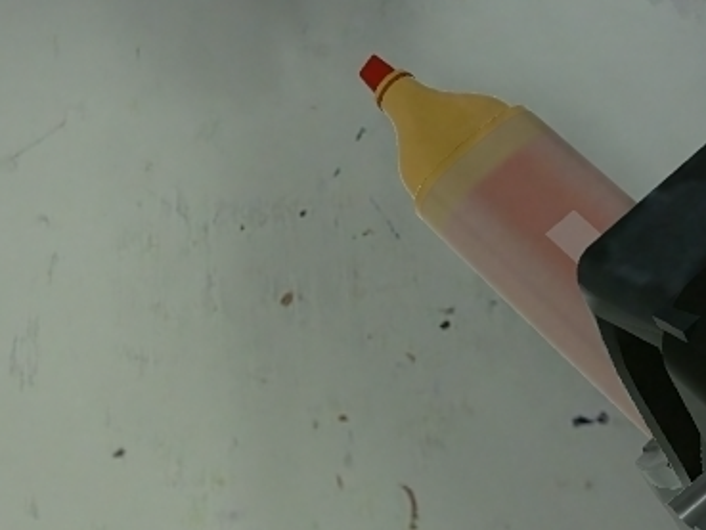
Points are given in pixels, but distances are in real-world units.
Please estimate how far pixel (291, 354) lies from pixel (473, 458). A rough figure will do.

4cm.

What is the distance between pixel (310, 485) and pixel (647, 18), measured point to point? A rough figure will do.

12cm.

Tell me the distance from the viewpoint to pixel (647, 18). A rough figure will do.

34cm.

Please compute the straight-line distance between pixel (148, 102) and pixel (356, 368). A rough figure will do.

8cm.

In this picture, how far from the camera is pixel (291, 354)? A rough figure will do.

31cm.

From the camera, how far is pixel (473, 458)? A rough figure will do.

30cm.

Looking at this photo, what's the depth of pixel (293, 475)? A rough figure will do.

30cm.

